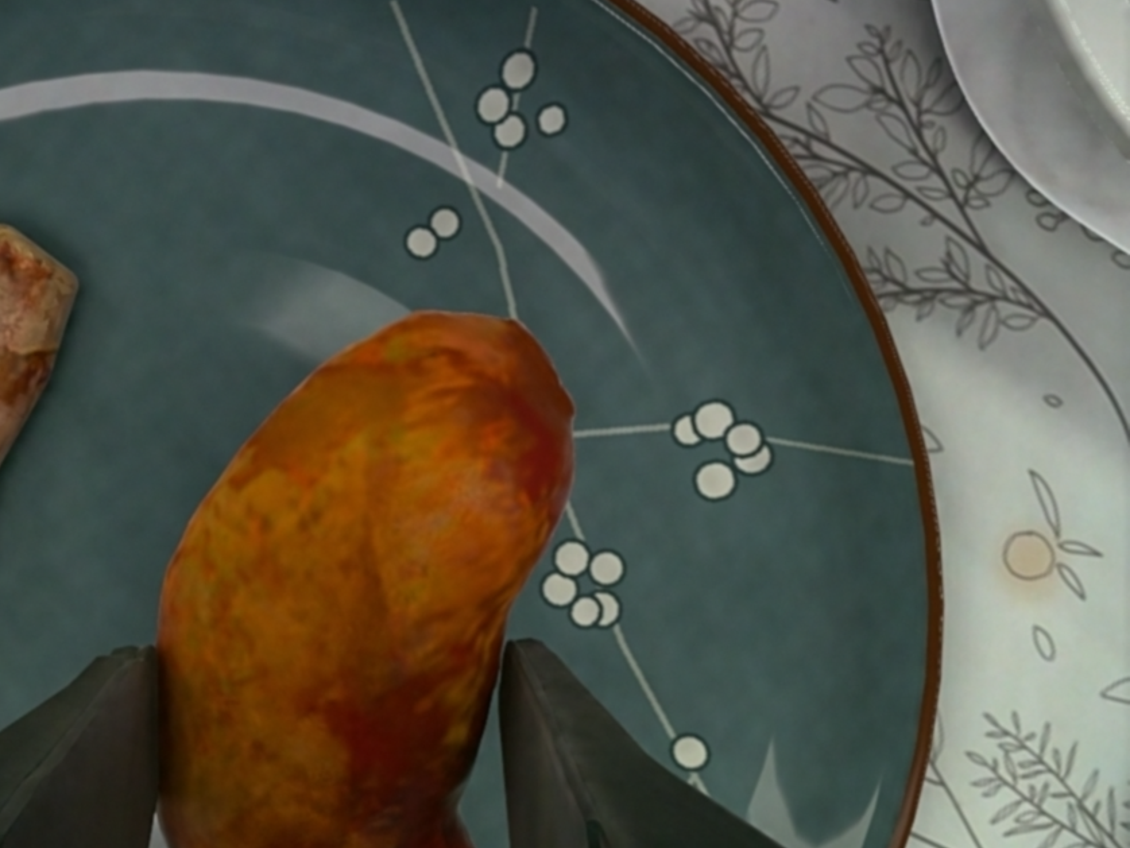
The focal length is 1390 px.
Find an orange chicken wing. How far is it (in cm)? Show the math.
Position in the image: (358, 743)
Edges: (157, 623), (499, 659)
Size in pixels = √((499 - 157)² + (659 - 623)²) = 344 px
Physical size ≈ 3.6 cm
Depth = focal length × physical size / size in pixels = 1390 × 3.6 / 344 = 14.5 cm
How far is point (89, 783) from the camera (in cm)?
11.8
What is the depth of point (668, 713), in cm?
21.5
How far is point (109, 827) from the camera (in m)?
0.126
